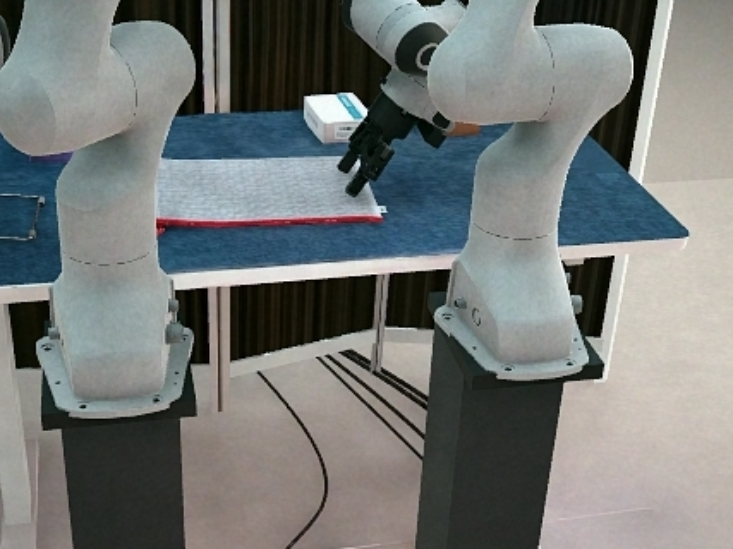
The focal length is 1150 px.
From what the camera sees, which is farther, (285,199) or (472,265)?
(285,199)

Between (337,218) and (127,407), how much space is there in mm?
576

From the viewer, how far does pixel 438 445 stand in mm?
1607

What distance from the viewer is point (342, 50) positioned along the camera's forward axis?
2.268 meters

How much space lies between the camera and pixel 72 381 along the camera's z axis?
128.8 centimetres

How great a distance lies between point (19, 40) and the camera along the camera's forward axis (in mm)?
1173

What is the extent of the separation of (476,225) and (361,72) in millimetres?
957

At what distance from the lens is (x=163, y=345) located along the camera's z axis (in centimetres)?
132.2

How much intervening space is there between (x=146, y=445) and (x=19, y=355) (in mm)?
1109

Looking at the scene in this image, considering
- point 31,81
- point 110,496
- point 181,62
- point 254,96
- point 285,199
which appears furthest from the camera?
point 254,96

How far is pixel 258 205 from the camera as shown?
1797mm

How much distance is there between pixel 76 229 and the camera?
1281 millimetres

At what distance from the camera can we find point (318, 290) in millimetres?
2516

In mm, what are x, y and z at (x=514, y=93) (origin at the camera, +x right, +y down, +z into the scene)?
(167, -205, 1296)

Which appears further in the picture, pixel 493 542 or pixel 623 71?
pixel 493 542

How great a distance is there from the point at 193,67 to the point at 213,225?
17.91 inches

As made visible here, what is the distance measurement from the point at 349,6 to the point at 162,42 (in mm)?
525

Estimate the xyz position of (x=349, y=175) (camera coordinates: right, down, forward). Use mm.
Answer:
(-29, -165, 1912)

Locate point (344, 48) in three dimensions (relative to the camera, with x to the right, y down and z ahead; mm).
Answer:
(-44, -446, 2267)

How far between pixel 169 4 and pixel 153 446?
3.240 feet

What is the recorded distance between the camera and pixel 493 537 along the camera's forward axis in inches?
63.54

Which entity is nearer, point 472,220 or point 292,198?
point 472,220

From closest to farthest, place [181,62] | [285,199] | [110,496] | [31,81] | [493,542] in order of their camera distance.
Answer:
[31,81] → [181,62] → [110,496] → [493,542] → [285,199]
